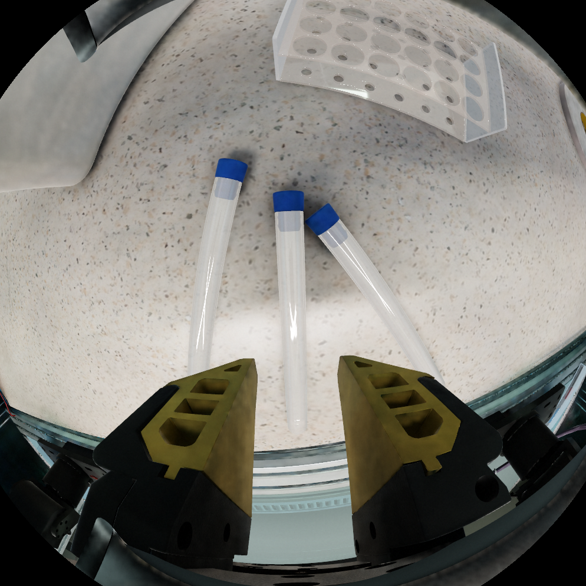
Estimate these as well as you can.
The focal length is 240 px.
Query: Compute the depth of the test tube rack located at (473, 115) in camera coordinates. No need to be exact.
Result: approx. 4 in
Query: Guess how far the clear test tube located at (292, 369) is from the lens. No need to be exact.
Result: approx. 5 in
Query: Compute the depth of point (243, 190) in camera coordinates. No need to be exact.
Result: approx. 5 in
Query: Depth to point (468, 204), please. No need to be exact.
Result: approx. 5 in
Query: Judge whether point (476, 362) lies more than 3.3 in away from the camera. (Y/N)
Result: Y
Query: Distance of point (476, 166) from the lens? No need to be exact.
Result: approx. 5 in
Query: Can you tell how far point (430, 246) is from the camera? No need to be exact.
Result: approx. 5 in
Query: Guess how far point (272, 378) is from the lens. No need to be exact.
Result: approx. 6 in
